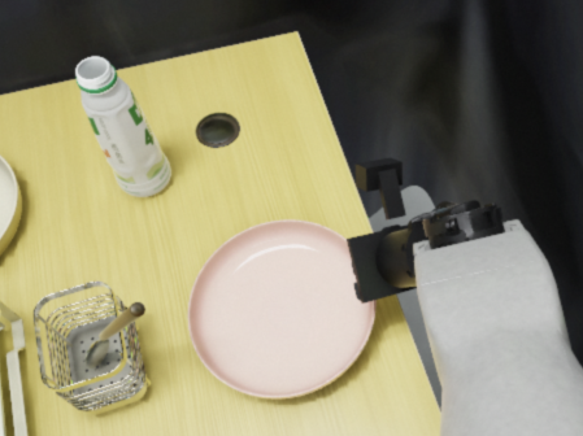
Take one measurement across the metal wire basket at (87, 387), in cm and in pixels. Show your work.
True size ≈ 13.5 cm
Edges: (75, 286), (102, 412)
Size in pixels = √((102 - 75)² + (412 - 286)²) = 129 px
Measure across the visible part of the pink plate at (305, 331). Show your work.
True size ≈ 20.6 cm
Edges: (240, 232), (317, 390)
Size in pixels = √((317 - 240)² + (390 - 232)²) = 176 px
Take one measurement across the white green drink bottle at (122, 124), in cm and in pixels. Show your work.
True size ≈ 5.9 cm
Edges: (96, 138), (144, 114)
Size in pixels = √((144 - 96)² + (138 - 114)²) = 54 px
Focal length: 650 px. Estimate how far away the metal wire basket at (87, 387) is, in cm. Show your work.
Distance = focal length × true size / size in pixels = 650 × 13.5 / 129 = 68.0 cm
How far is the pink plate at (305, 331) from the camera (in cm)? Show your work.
Distance = focal length × true size / size in pixels = 650 × 20.6 / 176 = 76.1 cm
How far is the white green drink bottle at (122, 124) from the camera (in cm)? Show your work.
Distance = focal length × true size / size in pixels = 650 × 5.9 / 54 = 71.0 cm
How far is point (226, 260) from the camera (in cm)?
76.2
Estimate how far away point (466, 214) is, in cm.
52.5
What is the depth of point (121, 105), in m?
0.699
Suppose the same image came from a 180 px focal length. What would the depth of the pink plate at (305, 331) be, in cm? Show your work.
Distance = focal length × true size / size in pixels = 180 × 20.6 / 176 = 21.1 cm
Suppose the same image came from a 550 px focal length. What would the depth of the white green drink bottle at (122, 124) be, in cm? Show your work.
Distance = focal length × true size / size in pixels = 550 × 5.9 / 54 = 60.1 cm
